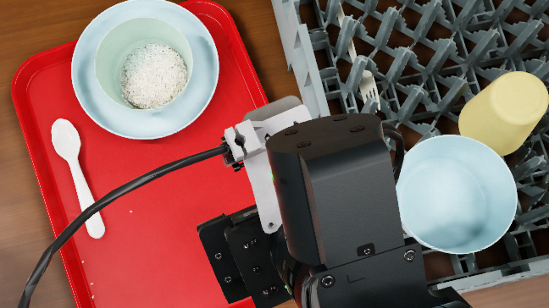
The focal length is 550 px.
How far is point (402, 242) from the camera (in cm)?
24.1
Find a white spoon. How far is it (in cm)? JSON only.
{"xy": [71, 140], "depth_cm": 69.3}
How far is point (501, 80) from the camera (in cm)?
54.4
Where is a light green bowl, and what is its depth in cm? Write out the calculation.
Position in the image: (152, 29)
Edge pixels: (128, 109), (158, 17)
Apparent span = sqrt((158 - 128)^2 + (109 - 17)^2) = 97 px
True span ≈ 11.8 cm
Depth = focal length * true span / apparent span = 550 * 11.8 / 97 = 66.9 cm
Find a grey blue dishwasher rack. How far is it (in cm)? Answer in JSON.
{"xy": [297, 36], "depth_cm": 63.8}
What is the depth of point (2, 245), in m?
0.67
